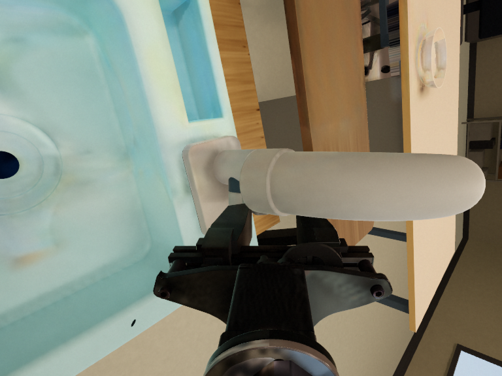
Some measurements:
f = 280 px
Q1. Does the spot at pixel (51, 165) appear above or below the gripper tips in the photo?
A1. Above.

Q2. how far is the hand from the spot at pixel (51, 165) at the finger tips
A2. Roughly 0.17 m.

